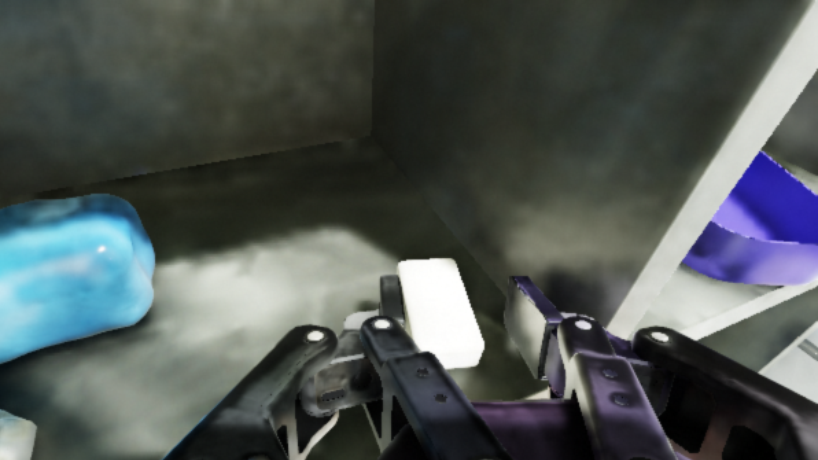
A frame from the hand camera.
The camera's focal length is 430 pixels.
Gripper pointing at the spot at 448,135 with under 4 centimetres of offset from its axis? No
How far do the arm's fingertips sit from the spot at 747,183 (cm)? A rough figure will do. 21 centimetres
Next target the spot at 754,231: what gripper-frame move gets the fingertips there (cm)? A rough figure will do. Right 17 centimetres, up 1 centimetre, forward 6 centimetres
how much further forward from the fingertips to the spot at 448,135
Give it in cm. A rough figure will do. 5 centimetres
